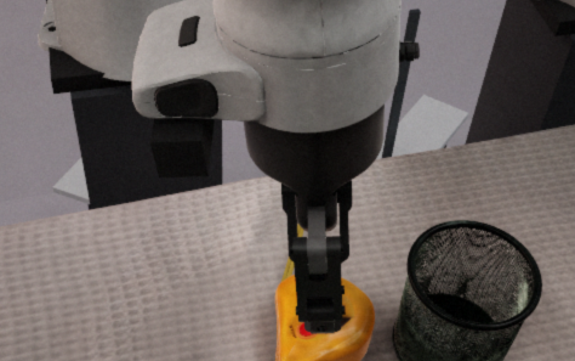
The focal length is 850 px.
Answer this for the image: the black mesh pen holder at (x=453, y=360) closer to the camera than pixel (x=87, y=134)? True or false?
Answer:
True
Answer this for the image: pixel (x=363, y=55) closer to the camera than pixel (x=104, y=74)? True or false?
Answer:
True
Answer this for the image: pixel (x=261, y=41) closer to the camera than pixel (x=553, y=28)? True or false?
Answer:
True
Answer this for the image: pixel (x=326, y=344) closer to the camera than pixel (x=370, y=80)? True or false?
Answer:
False
